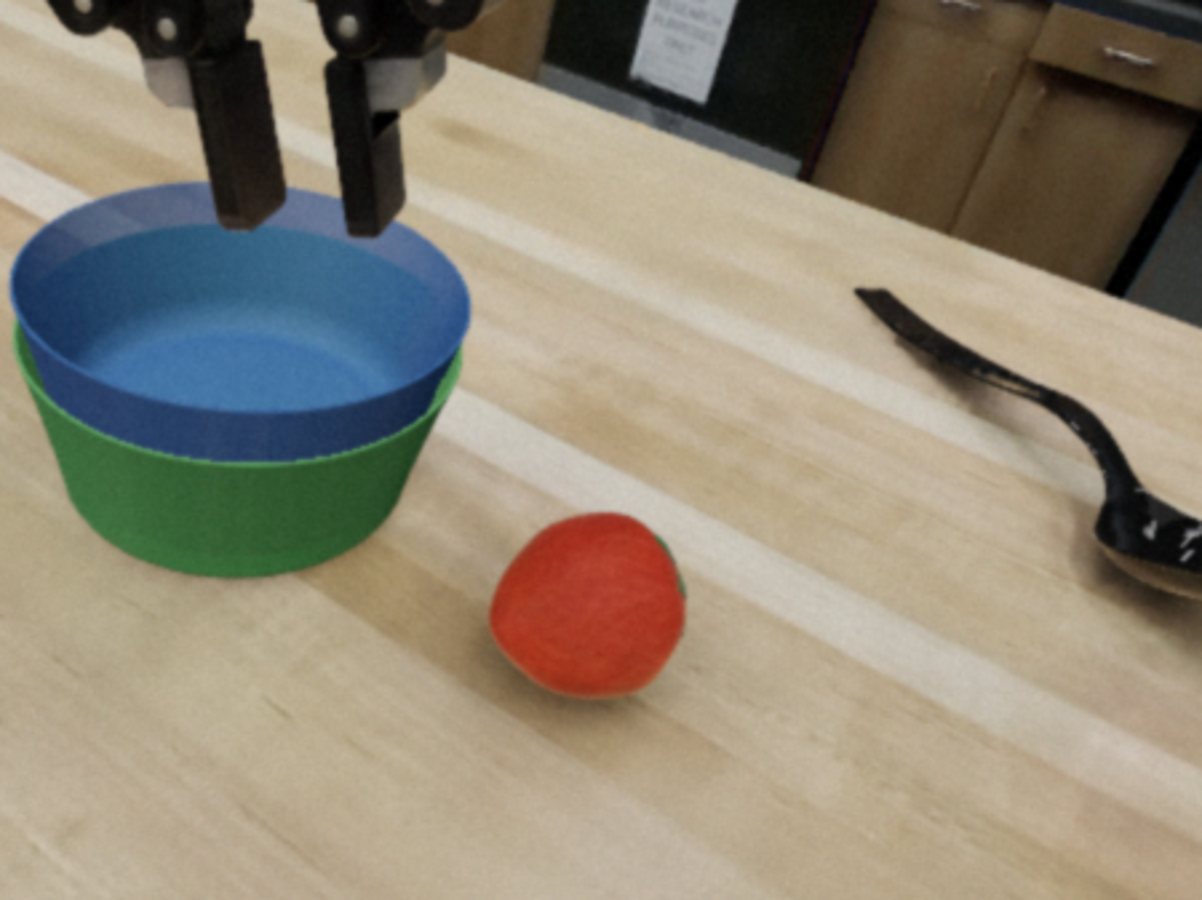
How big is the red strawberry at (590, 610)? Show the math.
Physical size ~ 4.5 cm
Endpoints: (526, 675), (662, 539)
Size in pixels = sqrt((662 - 526)**2 + (675 - 539)**2) = 192 px
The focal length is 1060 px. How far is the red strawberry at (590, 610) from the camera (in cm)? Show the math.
Depth = focal length * physical size / size in pixels = 1060 * 4.5 / 192 = 24.8 cm
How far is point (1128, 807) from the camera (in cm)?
26.3
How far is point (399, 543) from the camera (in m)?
0.300
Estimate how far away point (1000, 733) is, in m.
0.276
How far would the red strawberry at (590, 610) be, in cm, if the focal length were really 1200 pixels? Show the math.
Depth = focal length * physical size / size in pixels = 1200 * 4.5 / 192 = 28.1 cm
